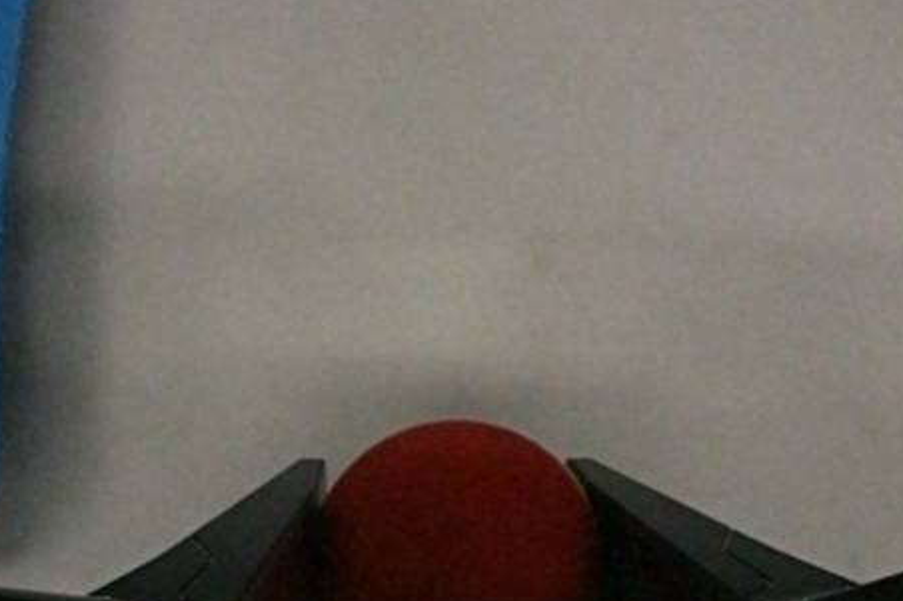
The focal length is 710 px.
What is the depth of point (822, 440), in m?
0.178
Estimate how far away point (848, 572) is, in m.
0.167
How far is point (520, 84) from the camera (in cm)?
20.9
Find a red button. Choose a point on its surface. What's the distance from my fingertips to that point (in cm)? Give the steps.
Where the fingertips would meet: at (434, 490), depth ≈ 11.1 cm
Red button: at (444, 586), depth ≈ 8.5 cm
Forward = object depth − fingertip depth = 8.5 − 11.1 = -2.6 cm
Right of the fingertips ≈ -0.1 cm
Down from the fingertips ≈ 0.8 cm
Total distance = √(forward² + right² + down²) = √((-2.6)² + (-0.1)² + 0.8²) = 2.7 cm
